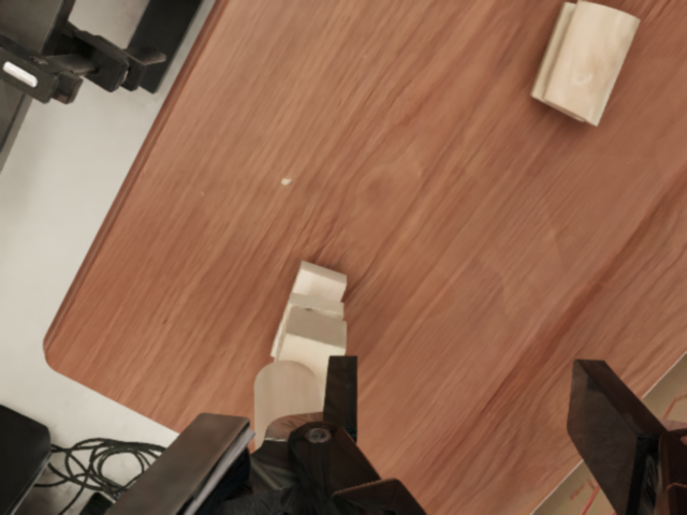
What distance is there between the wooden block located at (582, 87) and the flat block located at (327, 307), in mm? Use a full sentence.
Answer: The wooden block located at (582, 87) and the flat block located at (327, 307) are 163 mm apart.
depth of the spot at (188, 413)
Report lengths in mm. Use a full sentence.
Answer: The range from the camera to the spot at (188, 413) is 408 mm.
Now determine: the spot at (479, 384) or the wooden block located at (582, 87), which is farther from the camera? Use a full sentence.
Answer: Of the spot at (479, 384) and the wooden block located at (582, 87), the one sitting further away is the spot at (479, 384).
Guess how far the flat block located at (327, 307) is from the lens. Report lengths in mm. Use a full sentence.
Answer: From the look of it, the flat block located at (327, 307) is 318 mm from the camera.
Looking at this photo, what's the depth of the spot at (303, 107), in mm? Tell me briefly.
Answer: The spot at (303, 107) sits 335 mm from the camera.
